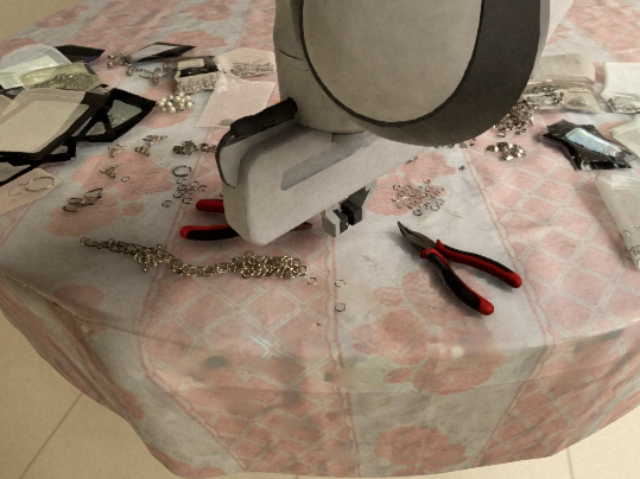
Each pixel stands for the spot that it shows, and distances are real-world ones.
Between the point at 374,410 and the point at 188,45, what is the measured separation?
667 millimetres

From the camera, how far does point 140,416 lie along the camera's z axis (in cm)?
42.8

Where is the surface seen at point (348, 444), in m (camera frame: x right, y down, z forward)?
(0.028, 0.187, 0.444)

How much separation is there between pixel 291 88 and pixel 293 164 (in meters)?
0.05

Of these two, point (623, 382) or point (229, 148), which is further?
point (623, 382)

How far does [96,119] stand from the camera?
23.35 inches

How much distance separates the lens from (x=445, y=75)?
151 mm

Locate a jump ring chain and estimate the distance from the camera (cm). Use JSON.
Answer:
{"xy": [265, 264], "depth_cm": 41.4}

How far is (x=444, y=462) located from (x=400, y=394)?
5.75 inches

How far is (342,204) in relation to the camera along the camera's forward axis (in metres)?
0.41

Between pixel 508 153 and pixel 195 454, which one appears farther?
pixel 508 153

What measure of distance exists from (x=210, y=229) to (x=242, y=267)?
0.05m

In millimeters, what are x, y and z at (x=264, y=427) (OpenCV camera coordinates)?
(-48, 168, 437)

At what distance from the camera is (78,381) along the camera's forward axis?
1.822 ft

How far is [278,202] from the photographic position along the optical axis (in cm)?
32.2

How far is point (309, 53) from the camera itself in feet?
0.57

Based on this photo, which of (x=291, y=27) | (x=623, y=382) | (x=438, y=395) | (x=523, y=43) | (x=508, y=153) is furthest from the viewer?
(x=508, y=153)

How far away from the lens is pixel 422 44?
14.6 centimetres
